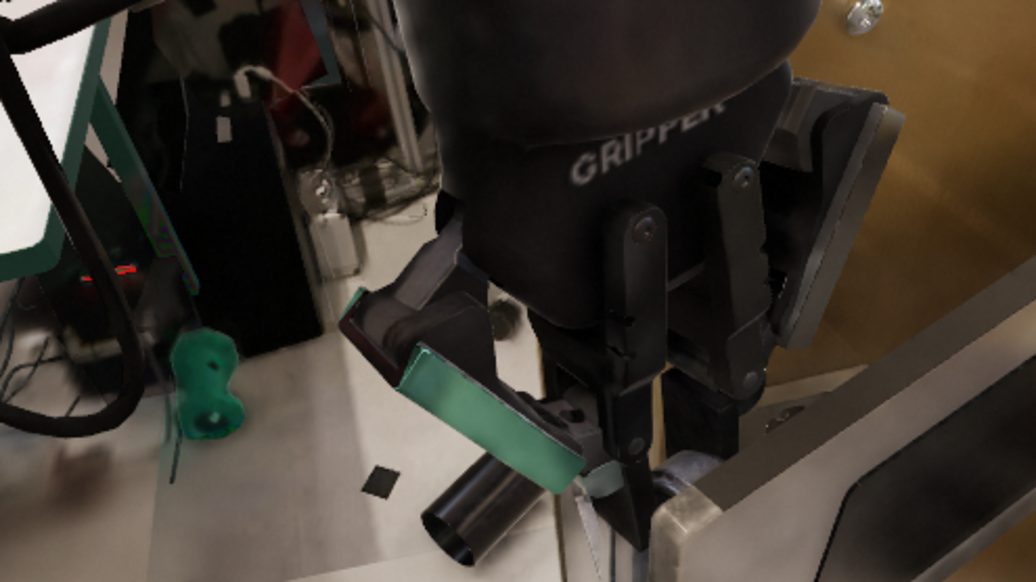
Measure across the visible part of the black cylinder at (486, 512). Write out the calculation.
Real size ≈ 10.7 cm
Edges: (455, 481), (506, 532)
Apparent size = √((506 - 455)² + (532 - 481)²) = 72 px
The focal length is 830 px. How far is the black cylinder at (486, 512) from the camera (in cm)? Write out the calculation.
Distance = focal length × real size / apparent size = 830 × 10.7 / 72 = 123.3 cm
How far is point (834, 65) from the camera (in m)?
0.241
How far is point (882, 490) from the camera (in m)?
0.211
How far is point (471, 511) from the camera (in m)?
1.217
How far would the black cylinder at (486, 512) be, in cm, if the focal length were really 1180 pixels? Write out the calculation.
Distance = focal length × real size / apparent size = 1180 × 10.7 / 72 = 175.4 cm
